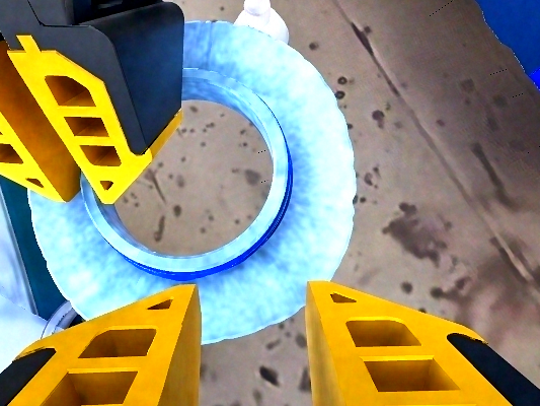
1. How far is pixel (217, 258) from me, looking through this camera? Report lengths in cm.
13
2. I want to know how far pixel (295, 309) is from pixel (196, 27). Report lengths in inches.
5
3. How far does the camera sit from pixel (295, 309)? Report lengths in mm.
145
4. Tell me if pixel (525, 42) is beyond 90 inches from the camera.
No.
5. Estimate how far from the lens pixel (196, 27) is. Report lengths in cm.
16
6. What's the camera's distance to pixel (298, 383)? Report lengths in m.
0.26
